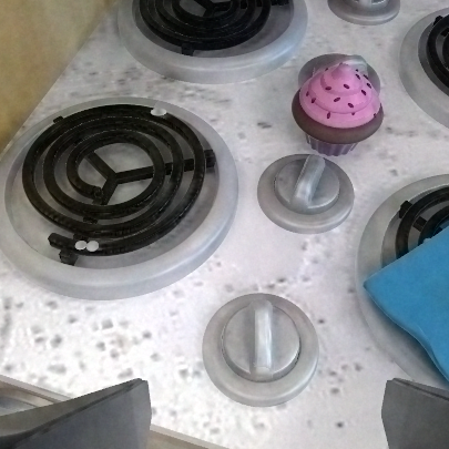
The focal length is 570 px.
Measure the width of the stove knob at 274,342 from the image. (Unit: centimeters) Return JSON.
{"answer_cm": 4}
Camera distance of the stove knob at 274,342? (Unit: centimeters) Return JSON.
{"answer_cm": 26}
